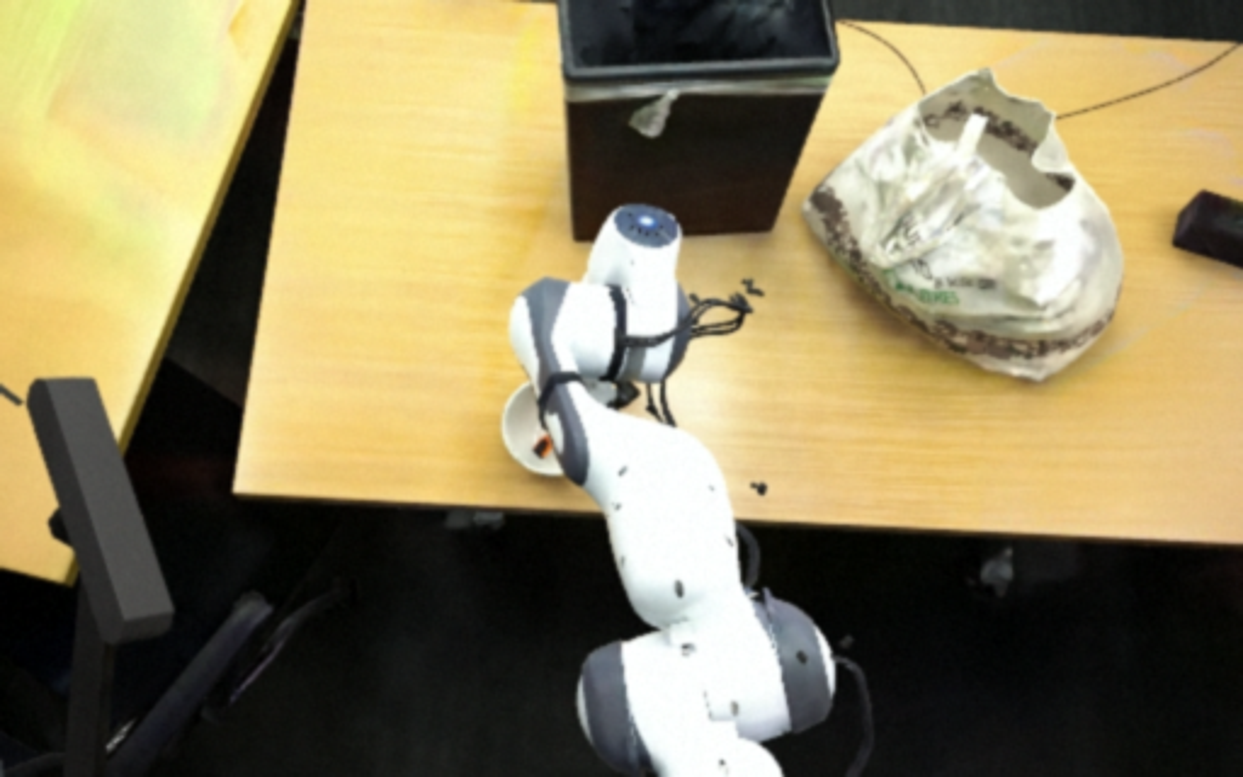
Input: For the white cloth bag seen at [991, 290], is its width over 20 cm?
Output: Yes
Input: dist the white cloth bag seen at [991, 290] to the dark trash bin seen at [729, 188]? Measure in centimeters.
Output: About 35 cm
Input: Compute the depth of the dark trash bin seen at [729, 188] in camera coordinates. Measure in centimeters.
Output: About 165 cm
